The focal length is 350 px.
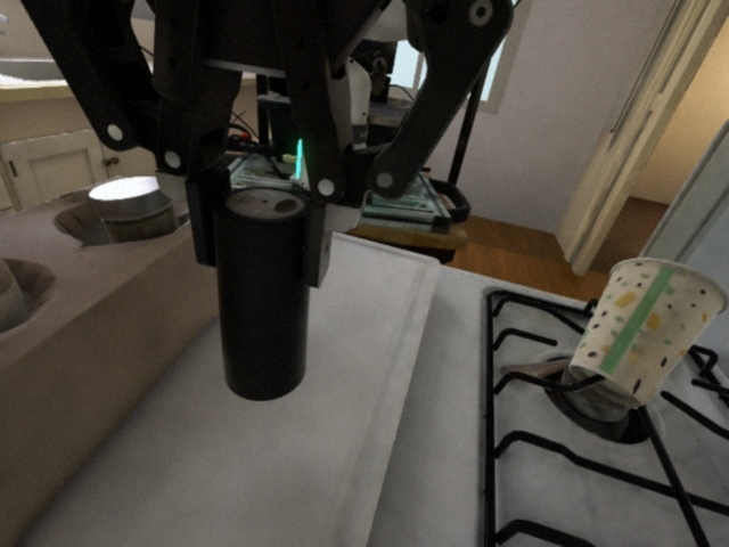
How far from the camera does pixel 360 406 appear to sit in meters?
0.224

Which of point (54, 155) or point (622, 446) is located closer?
point (622, 446)

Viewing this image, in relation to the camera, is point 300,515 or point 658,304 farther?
point 658,304

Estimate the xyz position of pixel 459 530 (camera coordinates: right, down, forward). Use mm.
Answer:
(57, 154, 210)

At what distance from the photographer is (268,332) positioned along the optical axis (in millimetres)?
143

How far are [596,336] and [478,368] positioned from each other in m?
0.103

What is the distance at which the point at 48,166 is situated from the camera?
4.439 feet

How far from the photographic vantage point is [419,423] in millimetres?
267

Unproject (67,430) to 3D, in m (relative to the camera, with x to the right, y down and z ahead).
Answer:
(-0.137, 0.072, 0.160)

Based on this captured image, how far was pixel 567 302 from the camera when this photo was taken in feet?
1.435

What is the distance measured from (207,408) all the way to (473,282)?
13.49 inches

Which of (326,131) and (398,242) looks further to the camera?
(398,242)

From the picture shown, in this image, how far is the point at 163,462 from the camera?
181 millimetres

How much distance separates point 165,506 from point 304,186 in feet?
2.096

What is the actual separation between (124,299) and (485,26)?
0.194 metres

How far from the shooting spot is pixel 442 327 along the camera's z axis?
0.366 m

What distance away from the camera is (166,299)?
21.2 cm

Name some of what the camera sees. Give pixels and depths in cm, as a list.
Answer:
- stove grate (558,537): 18.8 cm
- stove burner (597,402): 31.8 cm
- patterned paper cup (653,333): 27.8 cm
- black cylinder (272,218): 12.3 cm
